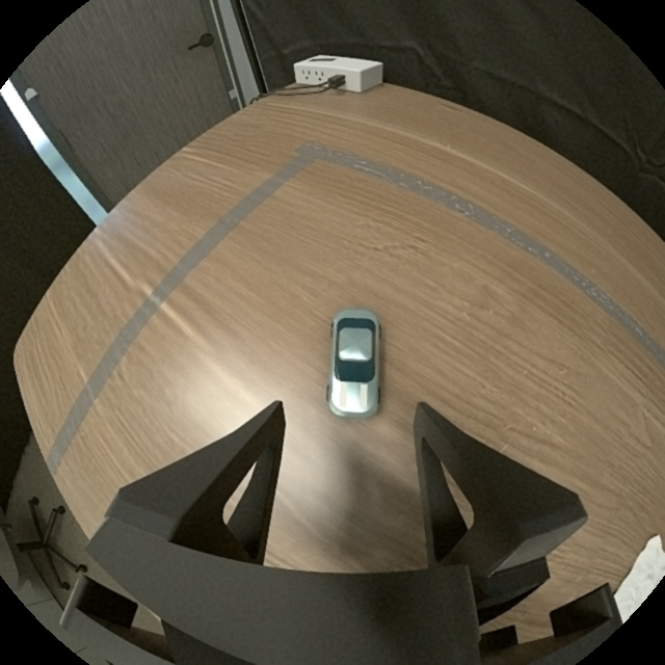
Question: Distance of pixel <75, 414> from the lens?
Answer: 18.0 centimetres

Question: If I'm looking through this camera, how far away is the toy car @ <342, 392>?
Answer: 16.5 centimetres

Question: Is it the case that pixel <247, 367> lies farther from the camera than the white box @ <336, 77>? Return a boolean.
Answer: False

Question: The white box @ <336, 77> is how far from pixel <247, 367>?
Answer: 44.6 centimetres

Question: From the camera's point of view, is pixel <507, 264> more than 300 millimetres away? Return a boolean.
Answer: False

